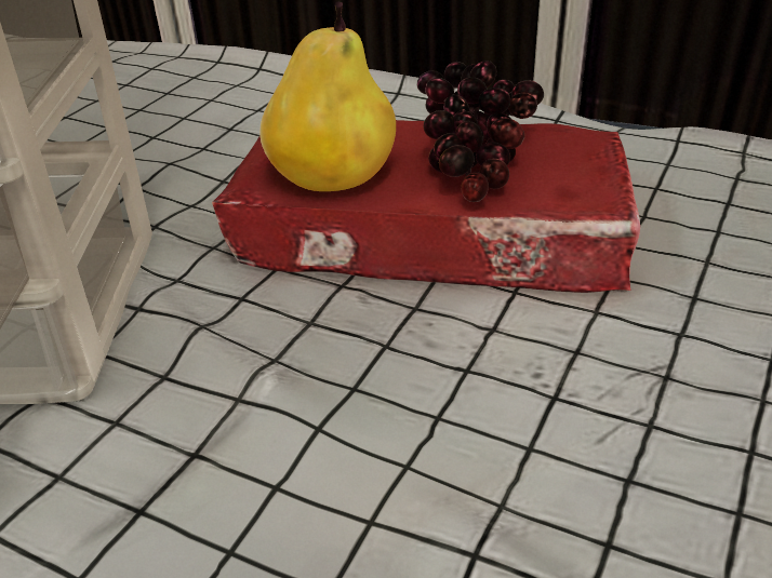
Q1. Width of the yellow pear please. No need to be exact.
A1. 3 inches

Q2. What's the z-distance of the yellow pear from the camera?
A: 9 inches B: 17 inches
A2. B

